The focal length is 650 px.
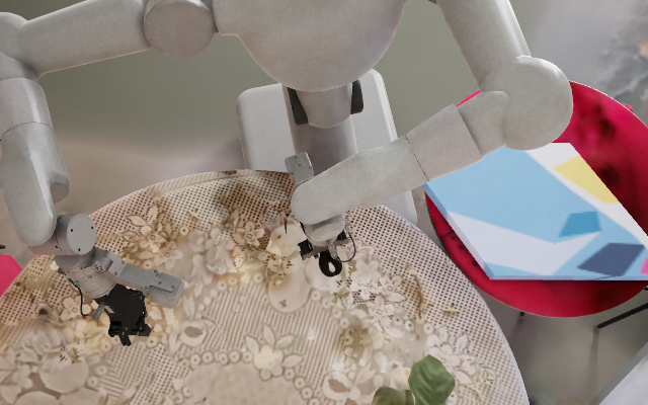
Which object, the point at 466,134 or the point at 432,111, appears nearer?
the point at 466,134

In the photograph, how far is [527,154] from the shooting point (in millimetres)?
1328

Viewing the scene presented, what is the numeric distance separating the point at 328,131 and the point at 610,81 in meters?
1.212

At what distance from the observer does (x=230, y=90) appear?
2364 mm

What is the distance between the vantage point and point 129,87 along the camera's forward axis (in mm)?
2379

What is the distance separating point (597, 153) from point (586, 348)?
909mm

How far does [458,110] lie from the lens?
91.5cm

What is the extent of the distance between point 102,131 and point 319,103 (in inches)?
50.18

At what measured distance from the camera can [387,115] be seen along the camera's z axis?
200.8 cm

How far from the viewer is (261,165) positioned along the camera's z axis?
196.5 centimetres

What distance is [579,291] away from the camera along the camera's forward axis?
1.295 m

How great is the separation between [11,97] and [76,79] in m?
1.523

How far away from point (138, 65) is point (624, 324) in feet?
6.235

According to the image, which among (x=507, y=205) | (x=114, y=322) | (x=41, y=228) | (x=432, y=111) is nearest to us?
(x=41, y=228)

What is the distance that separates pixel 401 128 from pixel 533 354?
87.3 centimetres

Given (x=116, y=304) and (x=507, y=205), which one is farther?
(x=507, y=205)

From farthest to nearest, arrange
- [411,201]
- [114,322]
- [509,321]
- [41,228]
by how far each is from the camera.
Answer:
[509,321] > [411,201] > [114,322] > [41,228]

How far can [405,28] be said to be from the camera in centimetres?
242.3

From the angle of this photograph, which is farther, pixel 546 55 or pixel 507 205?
pixel 546 55

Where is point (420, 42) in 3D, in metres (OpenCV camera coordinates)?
(0.357, -0.593, 2.404)

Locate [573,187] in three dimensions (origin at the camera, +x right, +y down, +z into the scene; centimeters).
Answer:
(49.9, -2.9, 130.2)

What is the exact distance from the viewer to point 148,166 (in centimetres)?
228.2

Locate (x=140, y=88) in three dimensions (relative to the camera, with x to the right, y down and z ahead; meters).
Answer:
(-0.671, -0.416, 2.376)
